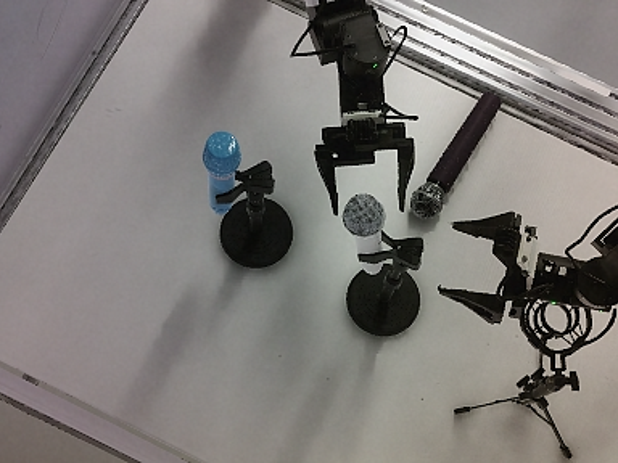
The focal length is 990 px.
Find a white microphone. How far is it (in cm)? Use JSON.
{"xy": [362, 224], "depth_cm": 112.0}
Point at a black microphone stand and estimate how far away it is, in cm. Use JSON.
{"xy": [245, 225], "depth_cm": 149.9}
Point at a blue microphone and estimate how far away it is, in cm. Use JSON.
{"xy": [221, 158], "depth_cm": 115.1}
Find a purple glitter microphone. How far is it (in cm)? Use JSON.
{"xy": [454, 163], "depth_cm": 153.4}
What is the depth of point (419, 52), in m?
1.62
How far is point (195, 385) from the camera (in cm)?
144.3
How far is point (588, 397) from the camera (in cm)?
148.5
